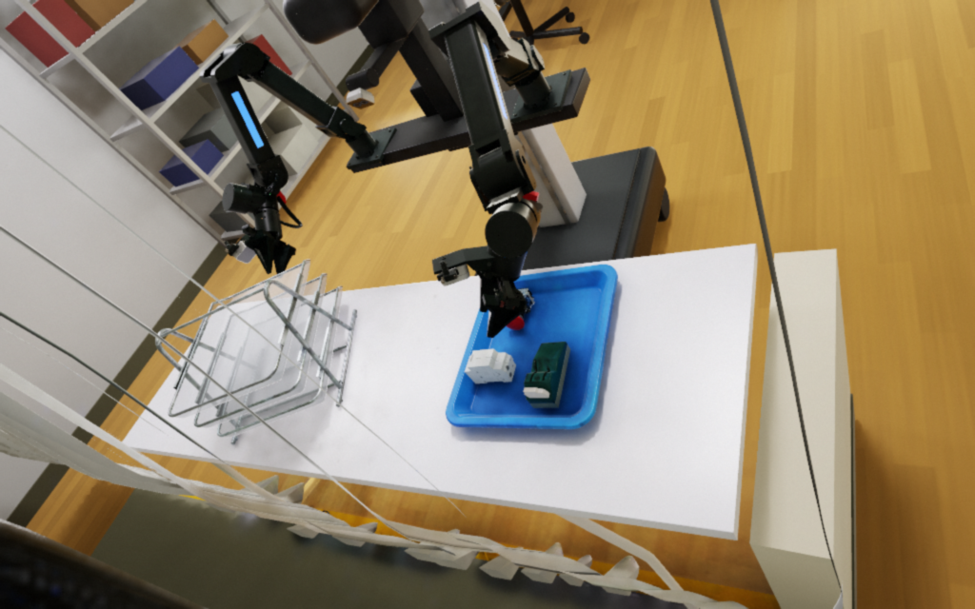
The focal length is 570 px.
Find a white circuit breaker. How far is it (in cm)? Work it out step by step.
Position in the image: (494, 365)
Edge pixels: (466, 366), (515, 366)
Apparent size = 515 − 466 = 49 px
True size ≈ 8.2 cm
Depth = focal length × true size ÷ apparent size = 570 × 8.2 ÷ 49 = 95.4 cm
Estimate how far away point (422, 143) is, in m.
1.39
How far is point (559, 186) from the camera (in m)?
1.67
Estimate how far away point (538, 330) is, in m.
0.96
